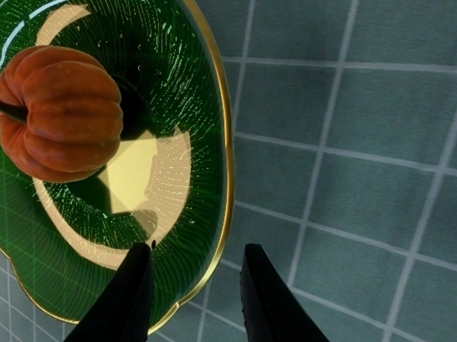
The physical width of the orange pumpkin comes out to 8 centimetres.
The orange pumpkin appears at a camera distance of 16 centimetres.
